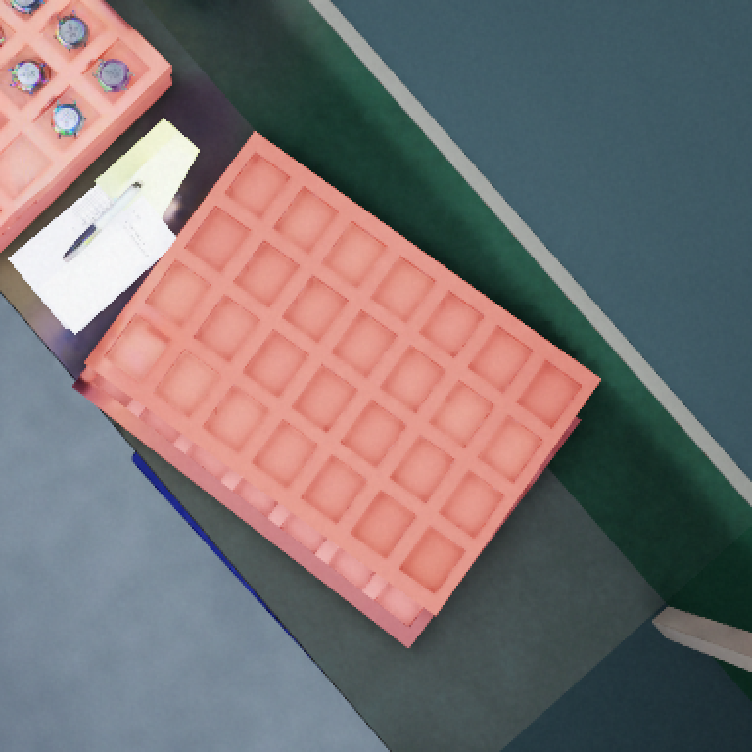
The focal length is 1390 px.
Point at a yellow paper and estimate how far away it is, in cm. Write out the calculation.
Location: (167, 161)
Edges: (129, 148), (174, 193)
Size in the image = √((174 − 129)² + (193 − 148)²) = 64 px
Physical size ≈ 8.4 cm
Depth = focal length × physical size ÷ size in the image = 1390 × 8.4 ÷ 64 = 182.4 cm
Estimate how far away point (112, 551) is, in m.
2.552
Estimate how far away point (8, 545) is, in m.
2.546
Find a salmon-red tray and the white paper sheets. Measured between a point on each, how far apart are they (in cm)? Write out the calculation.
Salmon-red tray: pixel (345, 402), depth ≈ 175.8 cm
White paper sheets: pixel (93, 273), depth ≈ 180.3 cm
Offset across the image ≈ 36.7 cm
Depth offset = 180.3 − 175.8 = 4.5 cm
Total distance = √(offset across the image² + depth offset²) = √(36.7² + 4.5²) = 37.0 cm
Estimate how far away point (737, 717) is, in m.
1.790
